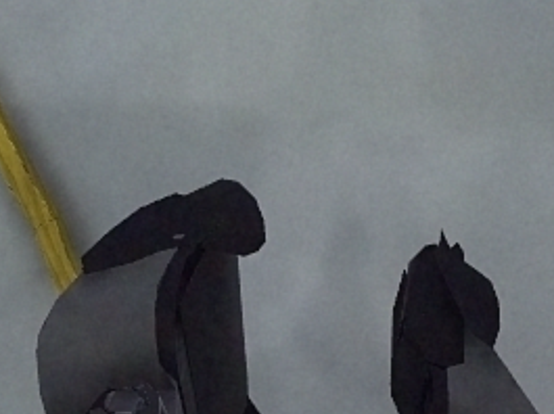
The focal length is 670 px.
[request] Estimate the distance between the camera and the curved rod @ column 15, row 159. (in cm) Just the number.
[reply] 17.3
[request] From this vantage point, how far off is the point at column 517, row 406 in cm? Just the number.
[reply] 9.4
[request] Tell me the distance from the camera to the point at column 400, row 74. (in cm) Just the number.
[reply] 18.3
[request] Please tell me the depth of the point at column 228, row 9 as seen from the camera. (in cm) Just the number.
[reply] 17.8
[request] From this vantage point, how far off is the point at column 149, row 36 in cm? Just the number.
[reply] 17.8
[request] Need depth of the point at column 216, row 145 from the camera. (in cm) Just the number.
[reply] 18.3
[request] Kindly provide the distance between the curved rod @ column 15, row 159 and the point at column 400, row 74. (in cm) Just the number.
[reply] 10.9
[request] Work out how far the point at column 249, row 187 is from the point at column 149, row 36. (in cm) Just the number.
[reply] 5.0
